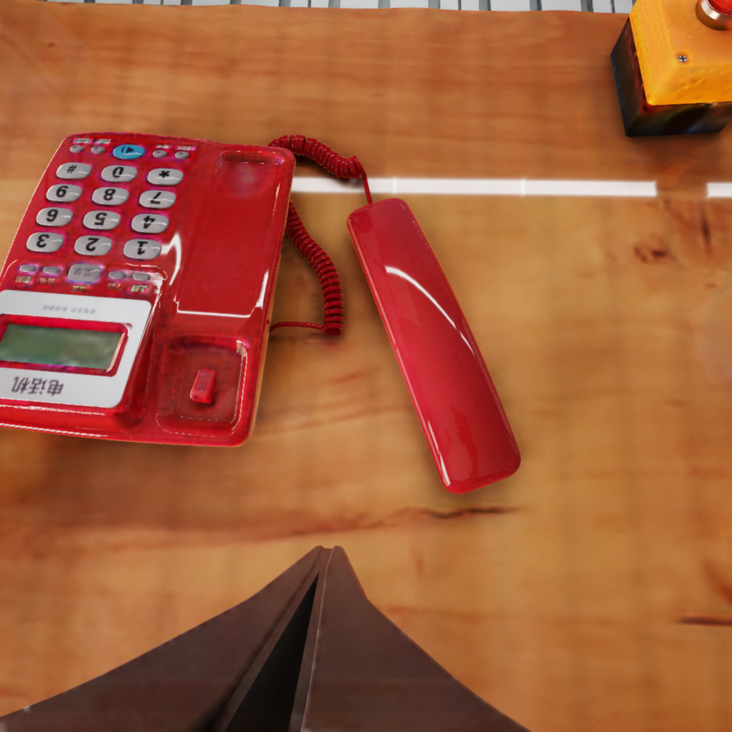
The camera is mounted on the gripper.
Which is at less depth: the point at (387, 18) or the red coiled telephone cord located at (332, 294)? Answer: the red coiled telephone cord located at (332, 294)
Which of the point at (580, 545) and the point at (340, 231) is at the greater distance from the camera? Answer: the point at (340, 231)
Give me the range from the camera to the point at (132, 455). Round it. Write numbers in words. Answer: thirty-three centimetres
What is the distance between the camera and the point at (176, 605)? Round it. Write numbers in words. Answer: thirty centimetres
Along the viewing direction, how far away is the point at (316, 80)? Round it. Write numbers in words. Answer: thirty-nine centimetres
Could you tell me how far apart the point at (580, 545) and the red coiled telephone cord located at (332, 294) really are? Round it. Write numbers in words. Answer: twenty-two centimetres
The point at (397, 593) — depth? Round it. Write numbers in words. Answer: thirty centimetres
